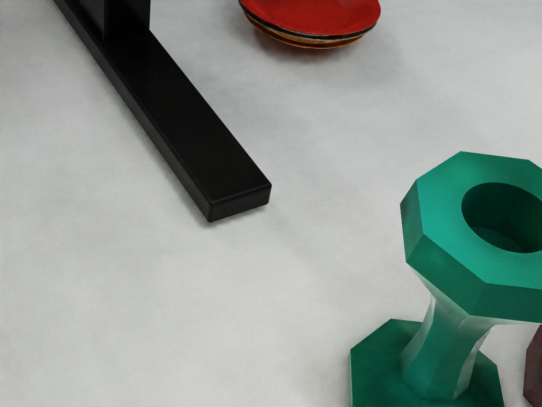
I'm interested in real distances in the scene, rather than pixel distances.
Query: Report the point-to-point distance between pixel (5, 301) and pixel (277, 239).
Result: 253 millimetres
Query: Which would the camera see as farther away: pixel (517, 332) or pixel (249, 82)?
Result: pixel (249, 82)
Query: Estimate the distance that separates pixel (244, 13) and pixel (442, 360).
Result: 545 millimetres
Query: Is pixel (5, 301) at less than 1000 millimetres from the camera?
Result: yep
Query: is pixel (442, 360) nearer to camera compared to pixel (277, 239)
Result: yep
